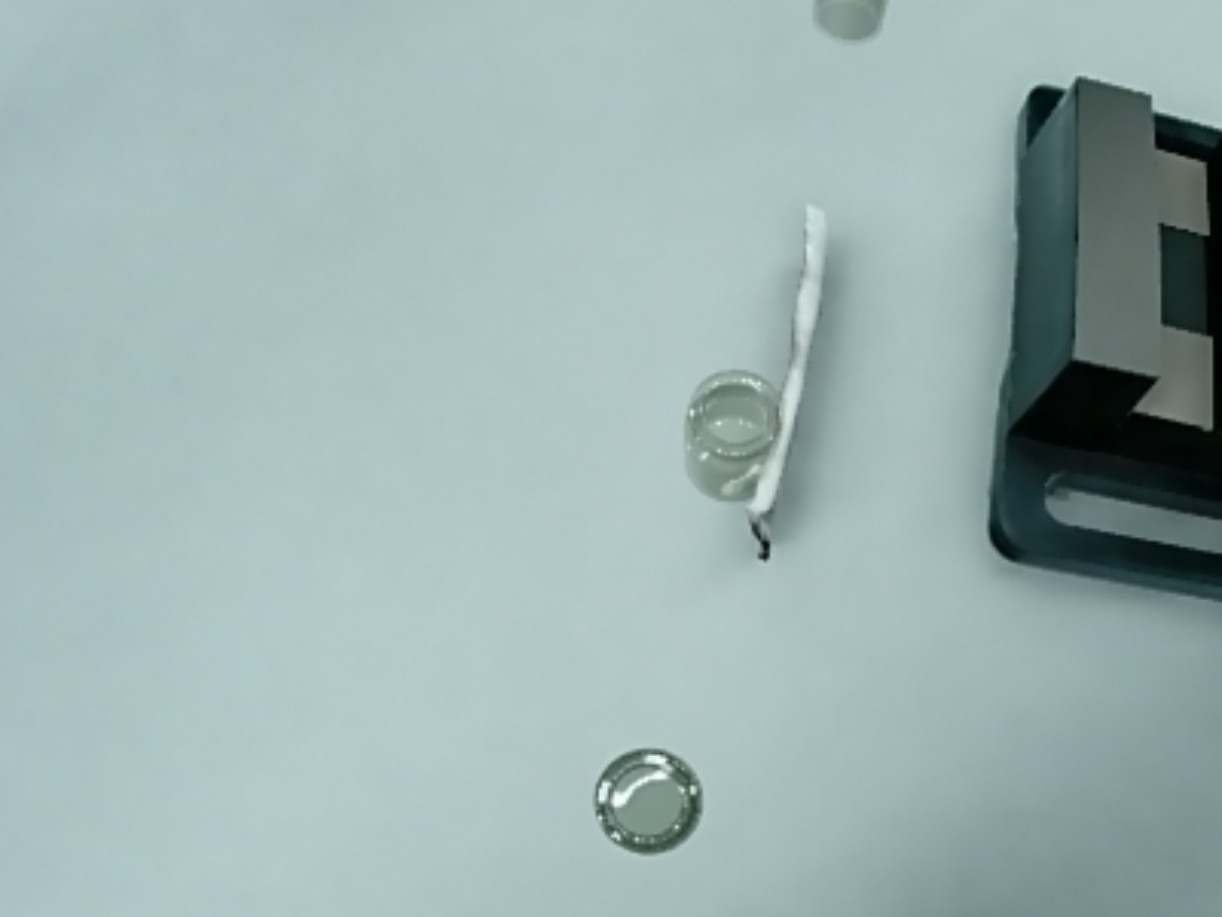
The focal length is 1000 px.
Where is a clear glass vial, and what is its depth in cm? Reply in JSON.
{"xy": [753, 420], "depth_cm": 23.1}
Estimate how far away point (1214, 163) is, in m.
0.226
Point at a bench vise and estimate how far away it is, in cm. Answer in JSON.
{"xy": [1110, 356], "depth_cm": 19.1}
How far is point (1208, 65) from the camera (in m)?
0.280
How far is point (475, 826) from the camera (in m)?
0.201
